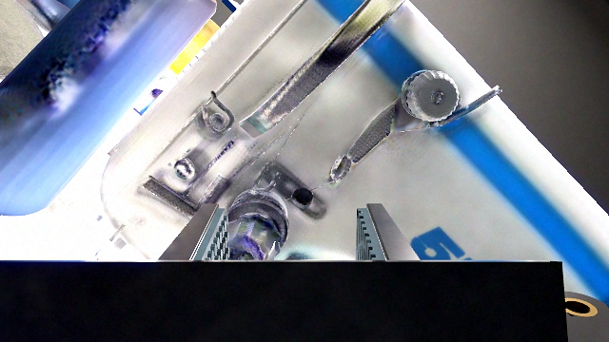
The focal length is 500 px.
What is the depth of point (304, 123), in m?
0.20
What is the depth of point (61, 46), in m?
0.25
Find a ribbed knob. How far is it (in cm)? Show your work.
Pixel: (445, 107)
Opposite edges: (406, 95), (458, 95)
Apparent size = 458 − 406 = 52 px
True size ≈ 1.8 cm
Distance from the camera = focal length × true size ÷ apparent size = 500 × 1.8 ÷ 52 = 17.3 cm
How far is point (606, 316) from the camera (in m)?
0.08
